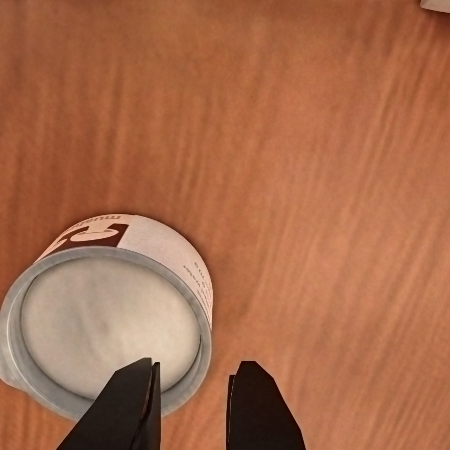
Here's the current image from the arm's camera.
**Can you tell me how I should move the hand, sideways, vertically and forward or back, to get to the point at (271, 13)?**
right 22mm; up 98mm; forward 50mm

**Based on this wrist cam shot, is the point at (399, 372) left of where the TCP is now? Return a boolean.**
false

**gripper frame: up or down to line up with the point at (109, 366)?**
down

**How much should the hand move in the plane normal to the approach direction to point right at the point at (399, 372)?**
right 80mm; down 35mm

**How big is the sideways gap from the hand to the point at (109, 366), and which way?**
left 31mm

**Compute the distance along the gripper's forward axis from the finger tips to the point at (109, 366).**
27mm

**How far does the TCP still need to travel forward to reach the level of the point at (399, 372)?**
52mm

